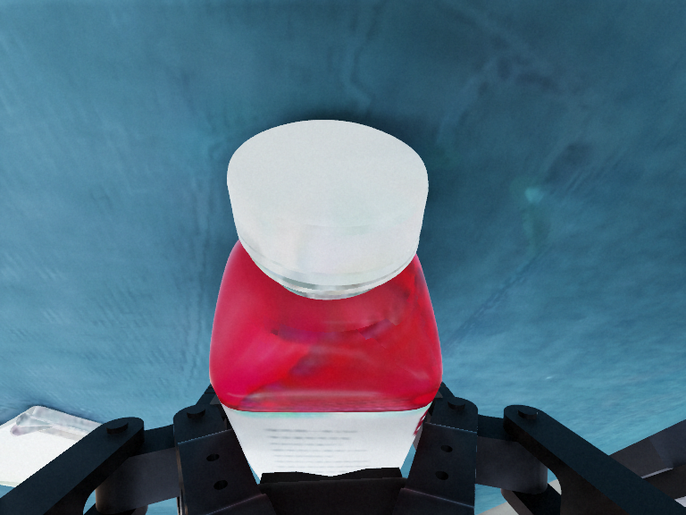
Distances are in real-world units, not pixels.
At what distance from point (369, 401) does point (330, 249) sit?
0.143 feet

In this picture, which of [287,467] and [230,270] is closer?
[230,270]

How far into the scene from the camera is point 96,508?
92 millimetres

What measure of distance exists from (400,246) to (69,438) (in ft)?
0.86

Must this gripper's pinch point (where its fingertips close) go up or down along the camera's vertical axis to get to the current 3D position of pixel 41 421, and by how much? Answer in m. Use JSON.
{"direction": "down", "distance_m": 0.043}

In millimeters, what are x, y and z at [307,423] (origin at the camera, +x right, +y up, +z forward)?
(-9, -44, 94)

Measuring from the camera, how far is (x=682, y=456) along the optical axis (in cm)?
41.0

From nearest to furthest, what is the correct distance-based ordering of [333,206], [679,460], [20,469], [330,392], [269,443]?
1. [333,206]
2. [330,392]
3. [269,443]
4. [20,469]
5. [679,460]

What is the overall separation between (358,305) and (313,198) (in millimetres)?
27

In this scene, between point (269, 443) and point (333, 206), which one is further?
point (269, 443)

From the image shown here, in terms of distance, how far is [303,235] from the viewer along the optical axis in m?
0.06

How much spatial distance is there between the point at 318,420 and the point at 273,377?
0.075 ft

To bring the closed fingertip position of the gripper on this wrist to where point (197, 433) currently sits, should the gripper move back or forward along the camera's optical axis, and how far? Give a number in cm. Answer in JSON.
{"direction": "back", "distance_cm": 5.5}

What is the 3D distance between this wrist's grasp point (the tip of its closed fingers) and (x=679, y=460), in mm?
498

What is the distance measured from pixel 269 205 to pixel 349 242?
0.01 m

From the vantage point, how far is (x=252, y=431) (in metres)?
0.10

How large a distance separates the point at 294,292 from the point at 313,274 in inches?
0.56

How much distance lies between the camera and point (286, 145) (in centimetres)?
7.6

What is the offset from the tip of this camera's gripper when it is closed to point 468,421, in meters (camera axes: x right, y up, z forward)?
(0.041, 0.008, -0.049)

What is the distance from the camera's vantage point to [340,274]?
0.218ft

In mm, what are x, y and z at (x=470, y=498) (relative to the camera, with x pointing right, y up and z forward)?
(22, -42, 63)

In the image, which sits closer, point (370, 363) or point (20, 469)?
point (370, 363)

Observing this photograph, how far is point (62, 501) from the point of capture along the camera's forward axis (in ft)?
0.23

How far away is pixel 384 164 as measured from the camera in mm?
72

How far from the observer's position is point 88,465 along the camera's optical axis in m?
0.08

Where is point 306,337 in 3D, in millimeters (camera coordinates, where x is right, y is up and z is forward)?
(-8, -17, 76)

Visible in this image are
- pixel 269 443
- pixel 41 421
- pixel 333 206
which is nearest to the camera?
pixel 333 206
